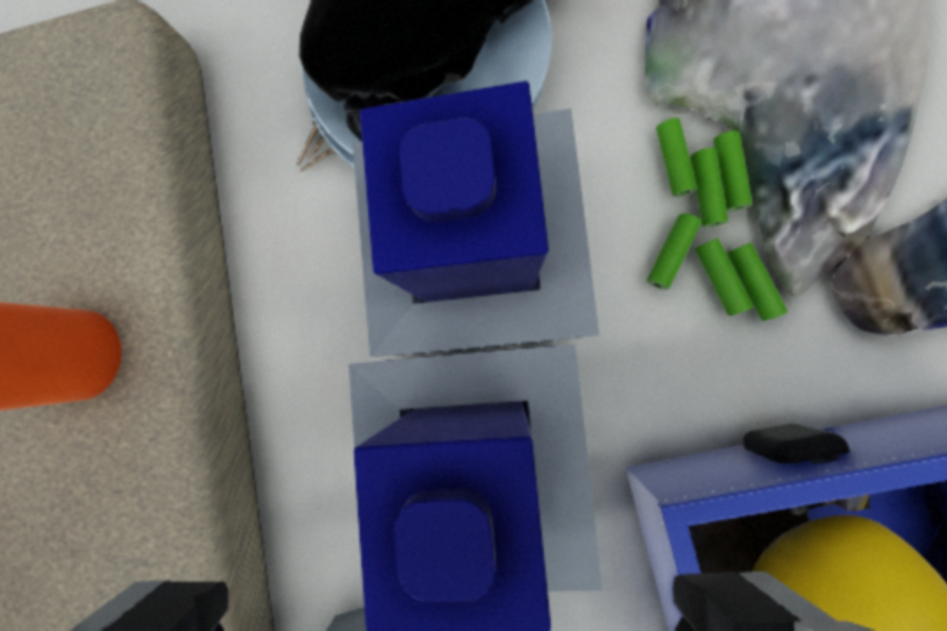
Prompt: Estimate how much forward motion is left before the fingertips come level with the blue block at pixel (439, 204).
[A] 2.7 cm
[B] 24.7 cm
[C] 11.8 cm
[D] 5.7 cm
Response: A

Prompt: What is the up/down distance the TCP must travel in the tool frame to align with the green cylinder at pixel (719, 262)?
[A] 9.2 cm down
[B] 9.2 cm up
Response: B

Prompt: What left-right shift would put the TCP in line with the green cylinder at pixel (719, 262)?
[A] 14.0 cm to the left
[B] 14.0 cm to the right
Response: B

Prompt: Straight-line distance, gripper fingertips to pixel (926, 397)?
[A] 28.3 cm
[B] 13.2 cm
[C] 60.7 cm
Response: A

